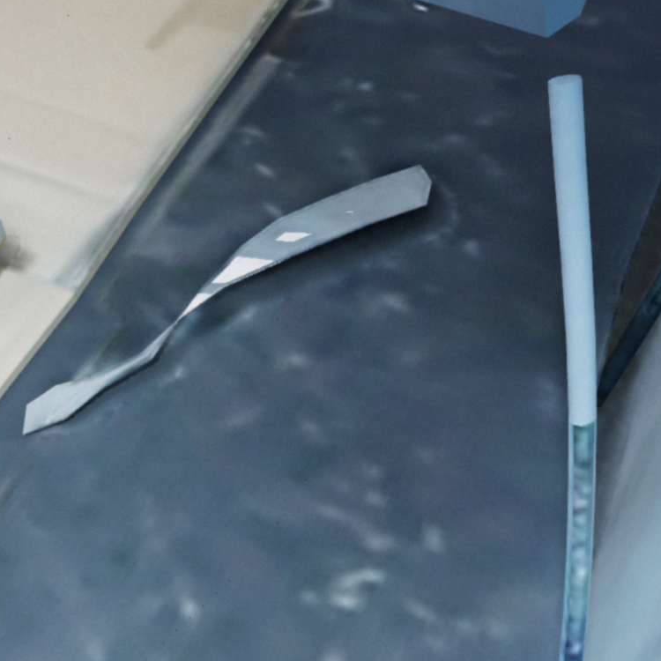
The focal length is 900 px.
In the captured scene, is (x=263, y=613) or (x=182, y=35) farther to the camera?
(x=182, y=35)

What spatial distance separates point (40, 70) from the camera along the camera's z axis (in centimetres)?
30.4

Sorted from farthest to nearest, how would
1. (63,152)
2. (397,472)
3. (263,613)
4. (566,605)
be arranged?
(63,152) → (397,472) → (263,613) → (566,605)

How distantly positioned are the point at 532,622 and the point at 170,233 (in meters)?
0.148

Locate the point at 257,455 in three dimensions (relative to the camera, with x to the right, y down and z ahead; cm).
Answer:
(-1.8, 3.1, 22.4)

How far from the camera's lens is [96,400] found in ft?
0.756

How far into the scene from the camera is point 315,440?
228 mm

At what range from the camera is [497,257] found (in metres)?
0.270

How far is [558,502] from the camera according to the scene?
22.2cm

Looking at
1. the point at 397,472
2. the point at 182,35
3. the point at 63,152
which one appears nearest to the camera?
the point at 397,472

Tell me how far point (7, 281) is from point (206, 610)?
10.9 centimetres

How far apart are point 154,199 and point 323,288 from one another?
61 mm

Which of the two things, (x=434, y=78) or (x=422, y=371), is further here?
(x=434, y=78)

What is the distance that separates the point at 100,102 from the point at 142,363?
0.107 m

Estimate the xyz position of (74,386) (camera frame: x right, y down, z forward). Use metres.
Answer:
(-0.066, 0.014, 0.230)

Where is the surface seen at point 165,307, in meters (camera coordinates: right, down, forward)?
(-0.046, -0.006, 0.251)

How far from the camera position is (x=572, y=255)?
3.79 inches

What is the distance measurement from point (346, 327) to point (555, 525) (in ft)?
0.251

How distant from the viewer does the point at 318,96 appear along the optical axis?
310 mm

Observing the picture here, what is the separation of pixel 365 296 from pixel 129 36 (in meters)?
0.137

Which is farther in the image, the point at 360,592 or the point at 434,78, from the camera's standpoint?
the point at 434,78

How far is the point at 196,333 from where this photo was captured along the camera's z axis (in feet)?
0.806

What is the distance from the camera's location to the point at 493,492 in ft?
0.729
